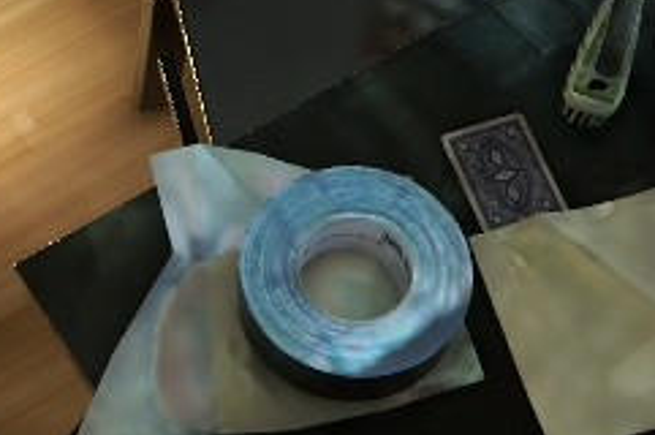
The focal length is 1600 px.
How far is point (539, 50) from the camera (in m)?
1.176
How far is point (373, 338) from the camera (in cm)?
104.2
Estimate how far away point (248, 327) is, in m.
1.073
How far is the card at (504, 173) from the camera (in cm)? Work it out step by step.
Actual span ≈ 6.4 cm
Edge pixels: (465, 191), (543, 156)
Span in pixels = √((543 - 465)² + (191 - 156)²) = 85 px
Depth = focal length × actual span / span in pixels = 1600 × 6.4 / 85 = 120.5 cm
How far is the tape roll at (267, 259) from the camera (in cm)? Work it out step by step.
Actual span ≈ 16.1 cm
Edge pixels: (354, 166), (354, 401)
Span in pixels = 401 - 166 = 235 px
Depth = focal length × actual span / span in pixels = 1600 × 16.1 / 235 = 109.6 cm
